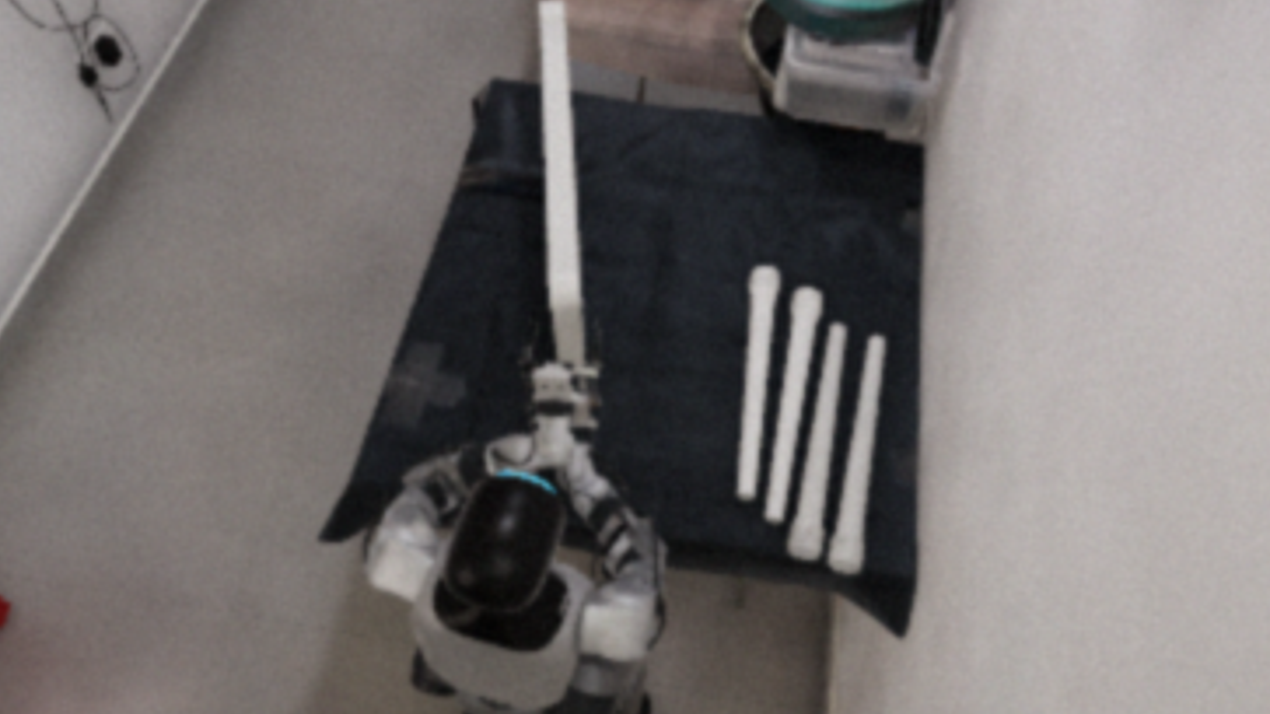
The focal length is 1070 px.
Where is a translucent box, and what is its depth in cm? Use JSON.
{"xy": [830, 92], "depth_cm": 199.5}
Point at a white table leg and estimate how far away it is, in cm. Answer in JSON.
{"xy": [851, 540], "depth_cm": 165.1}
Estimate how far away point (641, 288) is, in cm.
194.6
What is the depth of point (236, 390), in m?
2.588
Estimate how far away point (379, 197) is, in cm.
296.4
